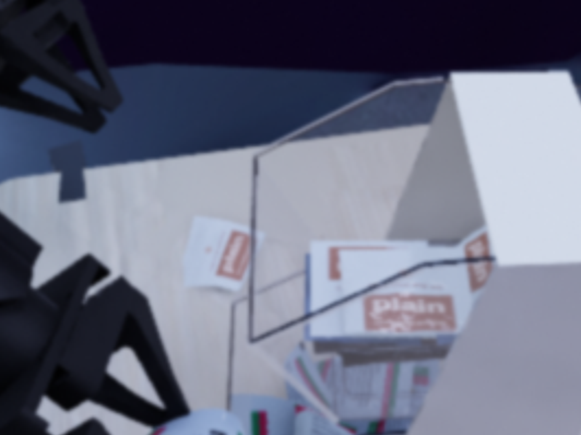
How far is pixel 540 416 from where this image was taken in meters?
0.46

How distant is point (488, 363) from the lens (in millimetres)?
425

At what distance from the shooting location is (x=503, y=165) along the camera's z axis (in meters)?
0.42

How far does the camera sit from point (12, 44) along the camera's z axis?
60.8cm

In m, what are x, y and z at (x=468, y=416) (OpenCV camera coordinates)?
(0.090, 0.100, 0.456)

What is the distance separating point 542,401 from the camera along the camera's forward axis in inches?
17.64

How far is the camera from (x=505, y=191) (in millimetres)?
408

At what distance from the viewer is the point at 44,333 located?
404 mm

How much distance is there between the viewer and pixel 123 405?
1.568 ft

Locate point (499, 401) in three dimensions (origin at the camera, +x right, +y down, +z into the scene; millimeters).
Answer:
(104, 90, 447)

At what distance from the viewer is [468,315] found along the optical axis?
404 millimetres

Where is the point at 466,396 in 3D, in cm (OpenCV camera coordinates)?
(8.7, 8.7, 44.4)
